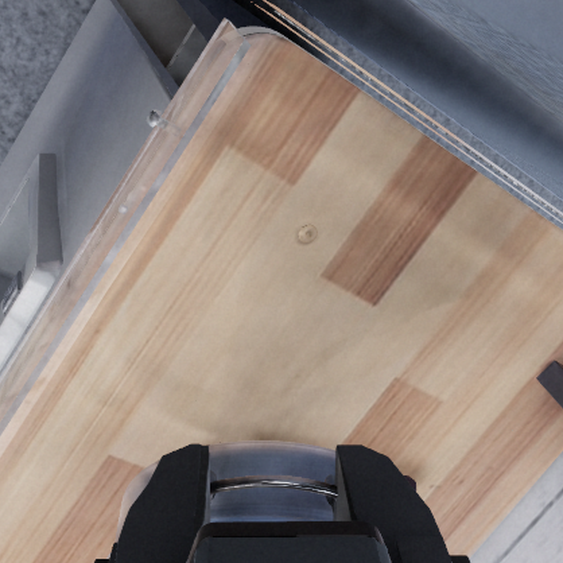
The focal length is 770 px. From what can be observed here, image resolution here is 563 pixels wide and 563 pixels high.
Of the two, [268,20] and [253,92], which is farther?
[268,20]

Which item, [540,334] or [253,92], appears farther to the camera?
[540,334]

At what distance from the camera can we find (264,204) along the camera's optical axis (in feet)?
0.90

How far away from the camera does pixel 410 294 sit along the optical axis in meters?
0.31

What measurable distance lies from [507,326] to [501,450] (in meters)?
0.07

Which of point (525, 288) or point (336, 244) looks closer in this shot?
point (336, 244)

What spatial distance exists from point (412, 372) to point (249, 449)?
0.443 feet

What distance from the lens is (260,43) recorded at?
0.816ft

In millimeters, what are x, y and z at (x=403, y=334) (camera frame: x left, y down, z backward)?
(-50, 22, -319)

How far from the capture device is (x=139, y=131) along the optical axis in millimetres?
383

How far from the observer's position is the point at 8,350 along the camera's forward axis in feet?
1.32

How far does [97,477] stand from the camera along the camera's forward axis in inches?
12.28

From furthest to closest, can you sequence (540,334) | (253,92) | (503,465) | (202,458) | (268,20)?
(268,20) > (503,465) > (540,334) > (253,92) > (202,458)

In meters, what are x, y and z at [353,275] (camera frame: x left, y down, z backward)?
(-0.028, -0.002, -0.300)

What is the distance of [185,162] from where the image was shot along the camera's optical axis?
26.0cm

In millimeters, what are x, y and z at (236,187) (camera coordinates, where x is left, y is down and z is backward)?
(16, -33, -270)

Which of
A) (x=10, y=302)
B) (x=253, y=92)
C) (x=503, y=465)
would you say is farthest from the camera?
(x=10, y=302)

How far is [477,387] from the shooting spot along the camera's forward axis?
344 mm

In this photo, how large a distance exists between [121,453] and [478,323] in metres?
0.16

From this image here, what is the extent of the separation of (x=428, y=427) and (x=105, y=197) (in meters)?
0.19

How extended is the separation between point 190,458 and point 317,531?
0.07 meters

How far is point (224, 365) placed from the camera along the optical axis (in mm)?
303

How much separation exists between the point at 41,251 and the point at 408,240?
0.21m
